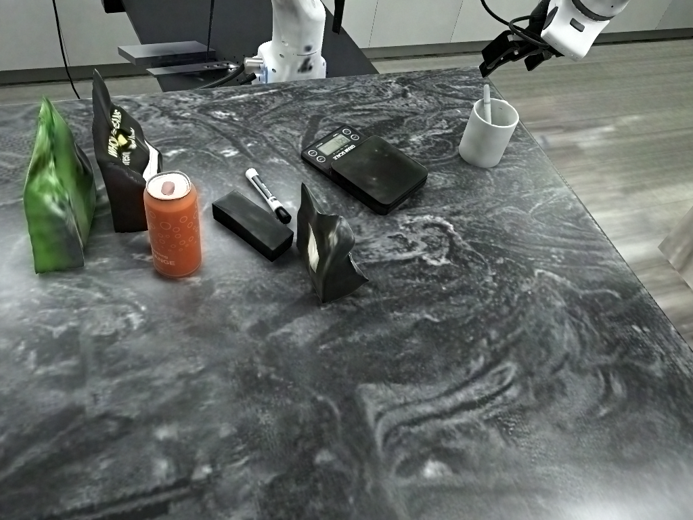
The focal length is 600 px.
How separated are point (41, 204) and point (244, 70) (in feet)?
2.535

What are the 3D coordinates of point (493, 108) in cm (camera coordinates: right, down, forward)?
(26.6, -27.3, 108.2)

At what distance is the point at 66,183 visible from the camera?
780mm

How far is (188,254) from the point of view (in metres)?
0.808

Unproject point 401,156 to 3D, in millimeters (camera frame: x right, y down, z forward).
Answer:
(96, -179, 1037)

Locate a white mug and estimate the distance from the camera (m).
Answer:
(484, 147), 1.056 m

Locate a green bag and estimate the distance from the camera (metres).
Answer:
(51,185), 0.739 metres

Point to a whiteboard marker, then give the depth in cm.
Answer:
(257, 183), 96.5 cm

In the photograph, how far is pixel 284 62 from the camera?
4.276 ft

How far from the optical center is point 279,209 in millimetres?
935

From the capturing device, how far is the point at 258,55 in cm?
142.6

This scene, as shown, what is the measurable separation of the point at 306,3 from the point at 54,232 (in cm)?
70.4

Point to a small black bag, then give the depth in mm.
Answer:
[342,277], 812 mm

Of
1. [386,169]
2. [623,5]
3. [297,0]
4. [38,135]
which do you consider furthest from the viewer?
[297,0]

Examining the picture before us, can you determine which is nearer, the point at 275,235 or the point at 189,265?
the point at 189,265

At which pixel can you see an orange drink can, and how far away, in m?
[174, 259], 0.804 m

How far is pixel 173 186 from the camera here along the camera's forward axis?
0.742 meters

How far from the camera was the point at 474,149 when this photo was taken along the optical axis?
3.506 feet

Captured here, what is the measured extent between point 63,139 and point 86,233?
0.143 m

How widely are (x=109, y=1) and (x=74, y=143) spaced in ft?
3.411

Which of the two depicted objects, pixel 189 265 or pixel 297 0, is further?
pixel 297 0

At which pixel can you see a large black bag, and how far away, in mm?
[113,155], 795 mm

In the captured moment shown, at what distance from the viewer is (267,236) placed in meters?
0.880
